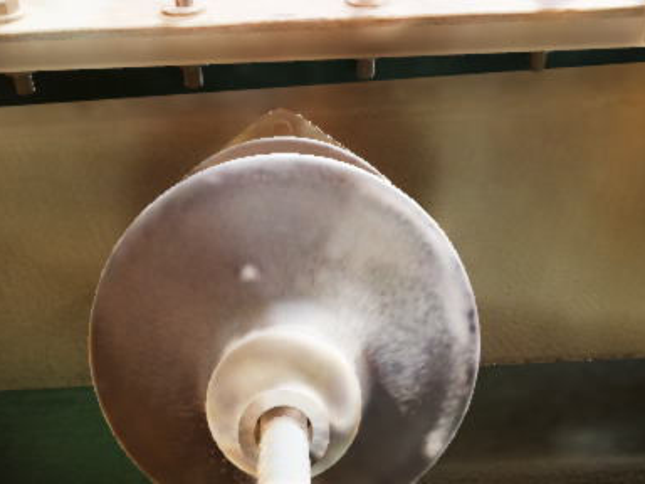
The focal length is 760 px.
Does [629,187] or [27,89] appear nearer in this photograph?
[27,89]

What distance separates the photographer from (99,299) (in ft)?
0.81

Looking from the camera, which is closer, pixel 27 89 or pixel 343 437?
pixel 343 437

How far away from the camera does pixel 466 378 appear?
0.26 metres

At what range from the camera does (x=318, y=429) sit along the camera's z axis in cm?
19.1

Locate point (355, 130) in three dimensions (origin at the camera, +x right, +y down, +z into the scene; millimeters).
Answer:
(19, -64, 435)

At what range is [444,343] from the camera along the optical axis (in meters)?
0.25

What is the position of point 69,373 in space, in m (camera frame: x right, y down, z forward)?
(-0.157, 0.082, 0.465)

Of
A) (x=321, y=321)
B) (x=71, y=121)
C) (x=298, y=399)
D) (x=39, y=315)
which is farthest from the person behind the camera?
(x=39, y=315)

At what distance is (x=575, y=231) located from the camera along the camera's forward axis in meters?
0.46

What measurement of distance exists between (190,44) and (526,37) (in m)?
0.17

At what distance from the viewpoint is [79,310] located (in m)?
0.45

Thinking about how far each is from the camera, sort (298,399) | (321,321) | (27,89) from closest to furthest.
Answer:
(298,399) < (321,321) < (27,89)

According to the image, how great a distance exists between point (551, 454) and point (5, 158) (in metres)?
0.49

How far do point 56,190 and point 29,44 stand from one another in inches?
3.81

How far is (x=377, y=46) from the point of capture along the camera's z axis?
380 millimetres

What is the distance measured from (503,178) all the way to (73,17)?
0.25 m

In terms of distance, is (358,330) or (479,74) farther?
(479,74)

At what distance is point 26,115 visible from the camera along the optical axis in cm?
42.4

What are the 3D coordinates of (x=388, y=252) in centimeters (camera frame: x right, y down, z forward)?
(2.1, 0.3, 24.0)

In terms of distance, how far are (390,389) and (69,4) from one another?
0.27 metres

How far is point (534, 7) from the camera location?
14.79 inches

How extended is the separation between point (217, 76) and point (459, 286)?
0.23 metres
